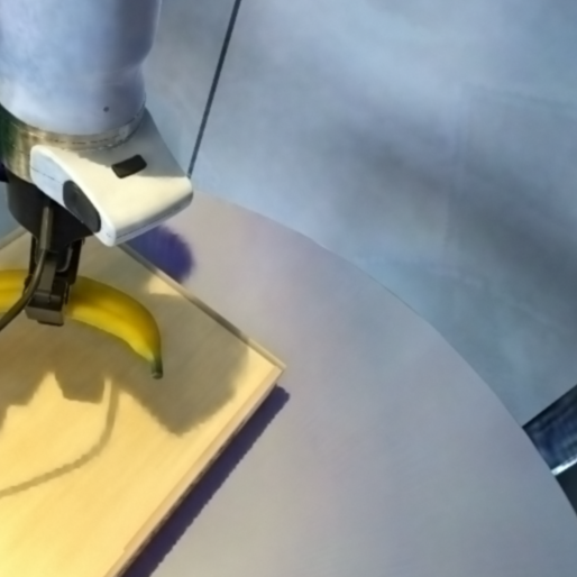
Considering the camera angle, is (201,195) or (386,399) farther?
(201,195)

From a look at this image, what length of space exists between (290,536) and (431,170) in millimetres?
893

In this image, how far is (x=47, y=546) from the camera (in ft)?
1.519

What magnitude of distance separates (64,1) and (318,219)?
1235mm

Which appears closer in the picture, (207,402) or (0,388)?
(0,388)

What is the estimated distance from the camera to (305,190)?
1.483 m

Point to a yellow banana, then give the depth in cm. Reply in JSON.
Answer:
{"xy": [92, 296], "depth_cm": 53.3}

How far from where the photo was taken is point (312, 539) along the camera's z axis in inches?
23.19

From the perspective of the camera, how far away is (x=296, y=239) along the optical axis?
2.657 feet

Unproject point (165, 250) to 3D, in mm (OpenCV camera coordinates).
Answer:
(-136, -42, 732)

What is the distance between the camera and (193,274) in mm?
725

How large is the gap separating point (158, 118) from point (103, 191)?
4.156 ft

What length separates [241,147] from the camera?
4.911ft

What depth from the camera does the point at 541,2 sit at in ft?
3.449

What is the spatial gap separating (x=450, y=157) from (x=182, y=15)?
2.020 feet

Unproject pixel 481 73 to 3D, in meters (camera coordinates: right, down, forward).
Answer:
(0.323, -0.363, 1.157)

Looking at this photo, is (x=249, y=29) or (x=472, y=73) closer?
(x=472, y=73)

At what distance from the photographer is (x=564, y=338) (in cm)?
139.7
